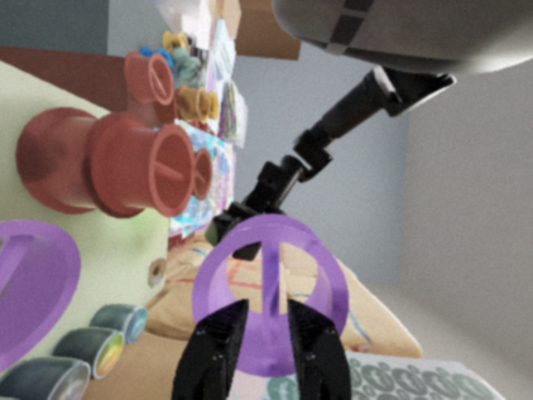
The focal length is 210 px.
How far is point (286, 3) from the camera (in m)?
0.21
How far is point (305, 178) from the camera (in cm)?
66.5
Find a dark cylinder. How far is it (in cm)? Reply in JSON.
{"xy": [96, 353], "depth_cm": 27.6}
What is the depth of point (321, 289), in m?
0.22
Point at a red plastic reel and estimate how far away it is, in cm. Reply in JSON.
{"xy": [42, 143], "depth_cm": 23.2}
